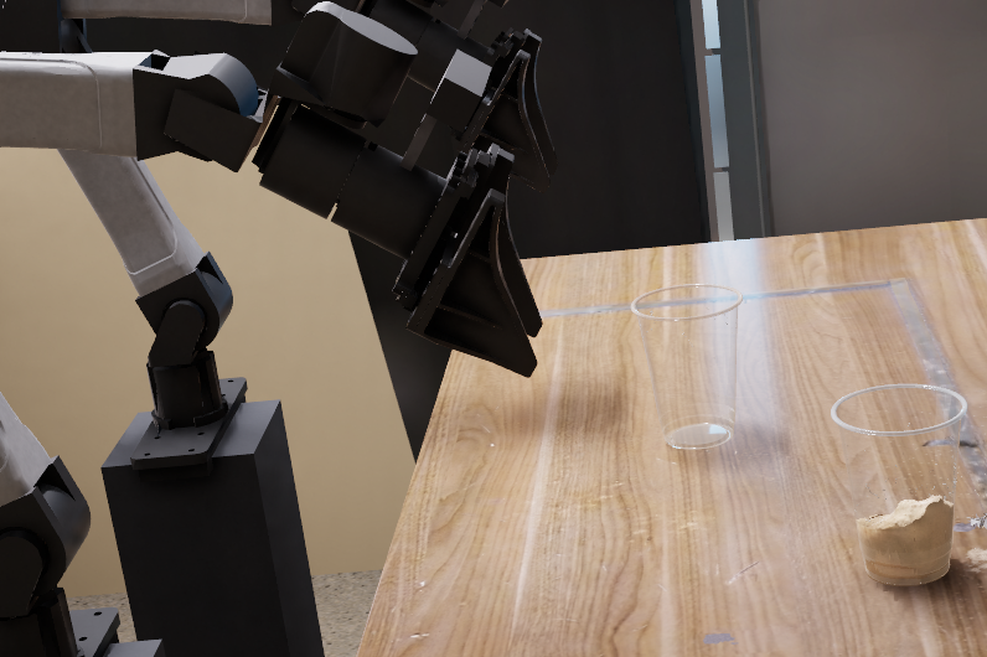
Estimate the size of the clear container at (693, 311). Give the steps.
Actual span ≈ 14.4 cm
Edges: (680, 448), (688, 283)
Span in the image = sqrt((688 - 680)^2 + (448 - 283)^2) = 165 px
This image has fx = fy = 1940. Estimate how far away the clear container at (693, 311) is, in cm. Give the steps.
Depth = focal length * actual span / span in the image = 1940 * 14.4 / 165 = 169.3 cm
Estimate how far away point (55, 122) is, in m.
1.182
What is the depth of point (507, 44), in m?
1.666
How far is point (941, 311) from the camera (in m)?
1.922
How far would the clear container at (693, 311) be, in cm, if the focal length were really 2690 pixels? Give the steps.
Depth = focal length * actual span / span in the image = 2690 * 14.4 / 165 = 234.8 cm
